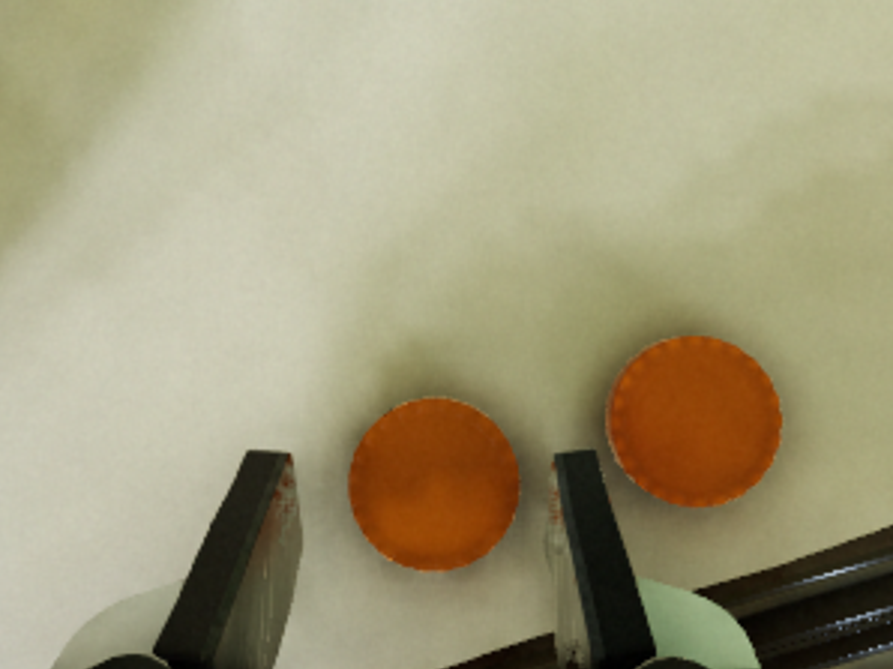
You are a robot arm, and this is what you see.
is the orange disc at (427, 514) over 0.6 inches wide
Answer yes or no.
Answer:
yes
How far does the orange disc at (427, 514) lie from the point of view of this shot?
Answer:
roughly 4.8 inches
